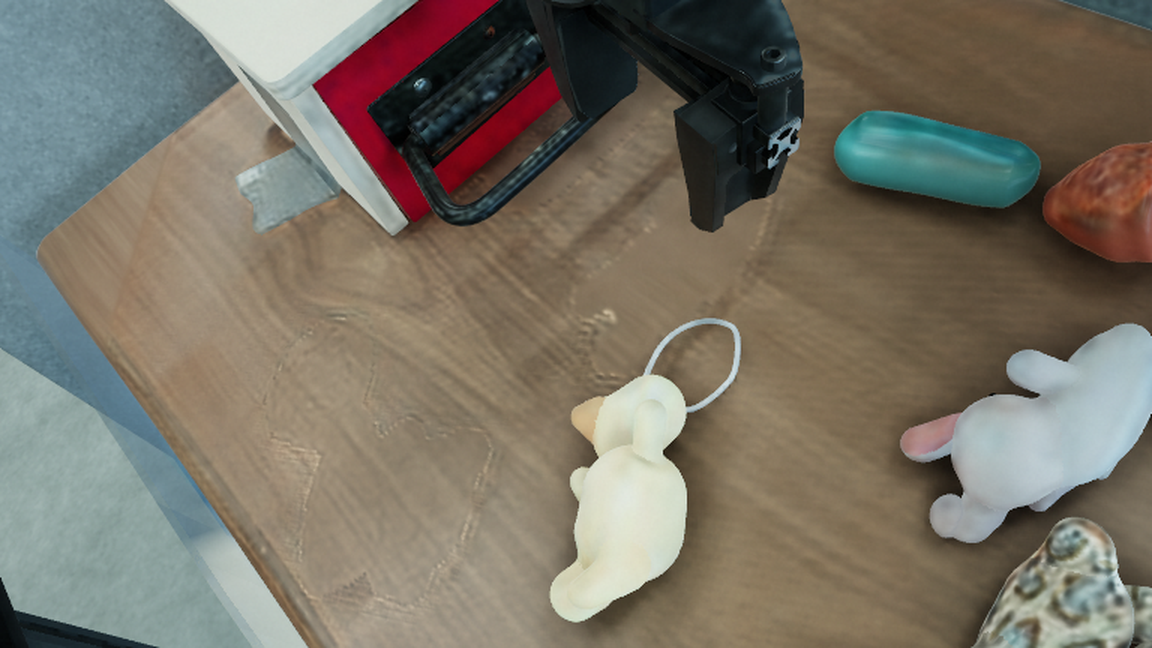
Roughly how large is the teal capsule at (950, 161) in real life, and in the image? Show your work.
Physical span ≈ 7.0 cm
Edges: (837, 139), (1037, 179)
Apparent span = √((1037 − 837)² + (179 − 139)²) = 204 px
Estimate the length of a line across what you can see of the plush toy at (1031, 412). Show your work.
Physical span ≈ 4.0 cm
Edges: (1006, 364), (1071, 488)
Apparent span = √((1071 − 1006)² + (488 − 364)²) = 140 px
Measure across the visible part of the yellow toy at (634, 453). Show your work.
Physical span ≈ 11.0 cm
Edges: (581, 620), (674, 330)
Apparent span = √((674 − 581)² + (620 − 330)²) = 305 px
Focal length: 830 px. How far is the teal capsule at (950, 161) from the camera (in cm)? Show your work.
Distance = focal length × physical span / apparent span = 830 × 7.0 / 204 = 28.5 cm
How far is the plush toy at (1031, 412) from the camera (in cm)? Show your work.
Distance = focal length × physical span / apparent span = 830 × 4.0 / 140 = 23.7 cm
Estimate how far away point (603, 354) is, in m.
0.321
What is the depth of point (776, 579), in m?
0.263
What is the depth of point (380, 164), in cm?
35.0
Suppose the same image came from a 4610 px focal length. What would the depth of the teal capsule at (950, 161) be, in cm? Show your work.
Distance = focal length × physical span / apparent span = 4610 × 7.0 / 204 = 158.2 cm
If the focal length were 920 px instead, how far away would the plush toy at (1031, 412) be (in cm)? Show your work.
Distance = focal length × physical span / apparent span = 920 × 4.0 / 140 = 26.3 cm
